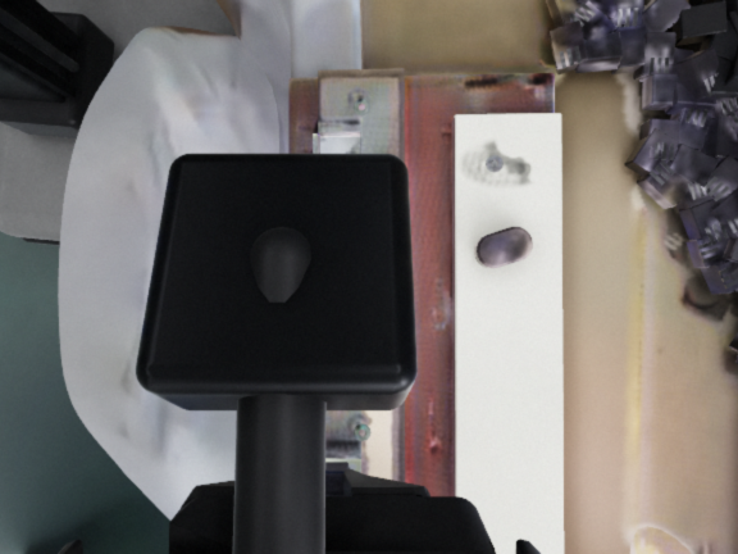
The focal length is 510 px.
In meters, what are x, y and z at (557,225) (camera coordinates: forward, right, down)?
(0.207, 0.075, -0.021)

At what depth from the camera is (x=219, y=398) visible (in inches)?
3.04

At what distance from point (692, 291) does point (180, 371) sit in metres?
0.228

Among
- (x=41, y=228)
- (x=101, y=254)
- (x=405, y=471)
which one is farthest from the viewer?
(x=41, y=228)

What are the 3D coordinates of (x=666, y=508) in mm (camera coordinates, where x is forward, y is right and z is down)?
(226, 129, 101)

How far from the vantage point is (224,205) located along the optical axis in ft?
0.271

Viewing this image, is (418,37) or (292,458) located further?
(418,37)

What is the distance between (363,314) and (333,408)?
0.021 meters

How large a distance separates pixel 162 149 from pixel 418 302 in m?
0.267

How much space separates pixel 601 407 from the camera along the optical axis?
0.227 metres

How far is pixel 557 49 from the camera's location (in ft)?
0.719

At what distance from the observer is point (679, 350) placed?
0.227m

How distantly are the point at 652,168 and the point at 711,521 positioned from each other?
6.08 inches

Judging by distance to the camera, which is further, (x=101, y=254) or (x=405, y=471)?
(x=101, y=254)

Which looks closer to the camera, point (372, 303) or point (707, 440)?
point (372, 303)

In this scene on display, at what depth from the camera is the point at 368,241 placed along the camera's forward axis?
0.081 metres

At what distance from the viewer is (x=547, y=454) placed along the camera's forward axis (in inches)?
8.13

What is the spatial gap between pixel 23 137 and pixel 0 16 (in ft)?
0.909

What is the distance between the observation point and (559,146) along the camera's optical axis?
8.18 inches

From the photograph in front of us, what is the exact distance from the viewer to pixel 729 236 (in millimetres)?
217

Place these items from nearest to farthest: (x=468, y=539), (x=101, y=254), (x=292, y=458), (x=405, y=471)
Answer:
1. (x=292, y=458)
2. (x=468, y=539)
3. (x=405, y=471)
4. (x=101, y=254)

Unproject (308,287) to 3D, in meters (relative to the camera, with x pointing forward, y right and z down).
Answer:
(0.077, -0.009, 0.002)

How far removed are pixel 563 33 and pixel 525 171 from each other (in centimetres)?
6.3
